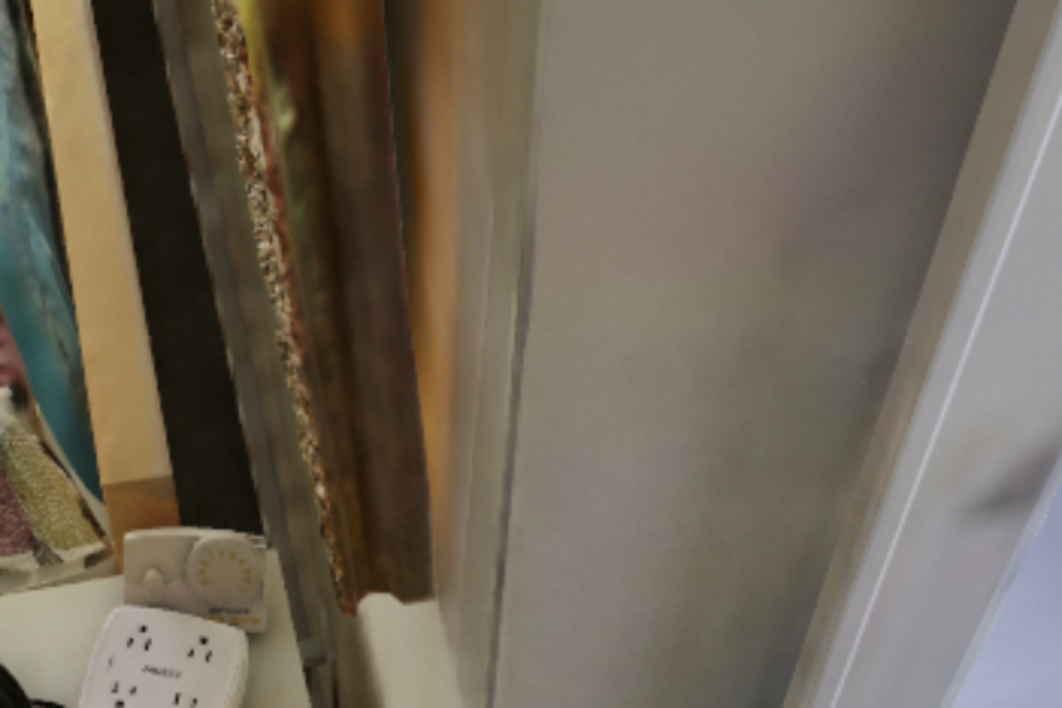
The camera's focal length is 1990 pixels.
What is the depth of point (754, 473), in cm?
78.3
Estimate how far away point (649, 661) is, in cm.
90.0
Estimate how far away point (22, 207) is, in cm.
174.6
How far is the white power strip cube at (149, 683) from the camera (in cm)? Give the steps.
Physical size ≈ 11.1 cm
Edges: (88, 668), (238, 706)
Size in pixels = √((238 − 88)² + (706 − 668)²) = 155 px
Depth = focal length × physical size / size in pixels = 1990 × 11.1 / 155 = 142.5 cm
